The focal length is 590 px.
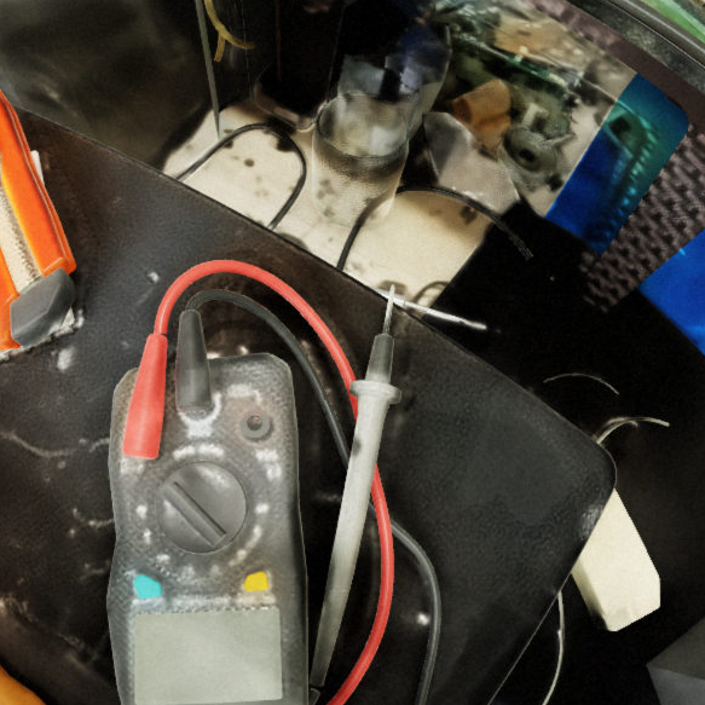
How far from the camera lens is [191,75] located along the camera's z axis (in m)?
0.56

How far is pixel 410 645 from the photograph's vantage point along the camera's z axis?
0.18 metres

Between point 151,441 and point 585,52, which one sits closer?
point 151,441

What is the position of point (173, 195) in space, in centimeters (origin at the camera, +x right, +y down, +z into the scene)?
(-7.3, -6.8, 23.5)

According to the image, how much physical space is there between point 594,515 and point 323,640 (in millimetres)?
113

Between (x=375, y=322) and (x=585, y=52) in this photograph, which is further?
(x=585, y=52)

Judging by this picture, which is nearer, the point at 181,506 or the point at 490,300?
the point at 181,506

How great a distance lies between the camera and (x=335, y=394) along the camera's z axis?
0.21 m

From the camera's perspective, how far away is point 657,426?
24.90 inches

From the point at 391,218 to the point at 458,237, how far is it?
0.270 feet

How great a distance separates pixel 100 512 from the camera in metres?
0.19

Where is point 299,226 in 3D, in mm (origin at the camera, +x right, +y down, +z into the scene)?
(-59, -146, 667)

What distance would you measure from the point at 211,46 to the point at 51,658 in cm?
64.5

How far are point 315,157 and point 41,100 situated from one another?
0.28 m

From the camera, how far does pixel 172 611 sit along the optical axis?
15.6cm

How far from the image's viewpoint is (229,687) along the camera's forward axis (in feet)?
0.49

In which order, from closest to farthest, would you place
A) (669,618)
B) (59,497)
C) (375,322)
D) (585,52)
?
(59,497) < (375,322) < (669,618) < (585,52)

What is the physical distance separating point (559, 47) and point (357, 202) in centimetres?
52.5

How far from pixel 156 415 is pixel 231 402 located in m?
0.03

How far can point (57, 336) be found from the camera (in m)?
0.21

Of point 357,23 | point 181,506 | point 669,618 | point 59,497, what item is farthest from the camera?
point 357,23

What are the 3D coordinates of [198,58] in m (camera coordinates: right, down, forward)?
(-0.149, -0.315, 0.555)

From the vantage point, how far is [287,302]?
22.3cm
